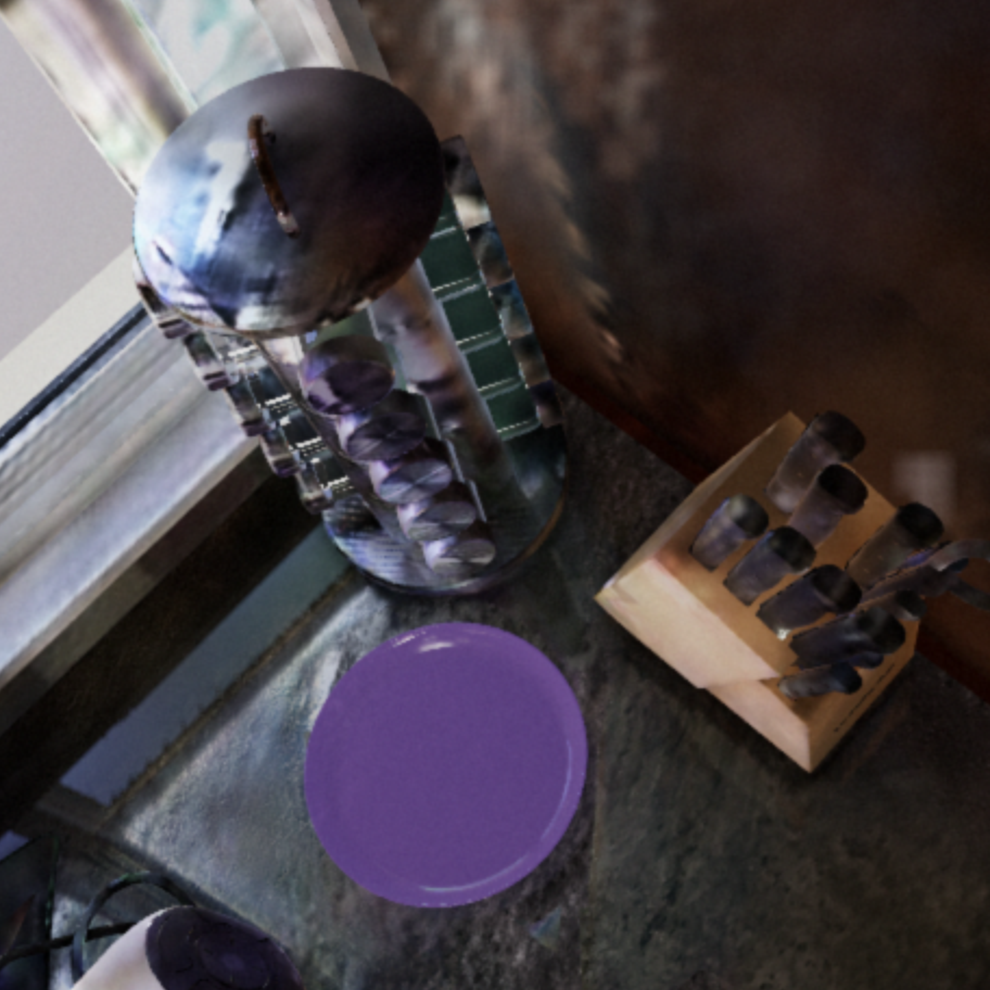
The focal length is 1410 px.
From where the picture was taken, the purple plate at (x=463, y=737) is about 926 millimeters away.
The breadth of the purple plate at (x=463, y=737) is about 188 millimeters.
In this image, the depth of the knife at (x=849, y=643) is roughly 633 millimeters.
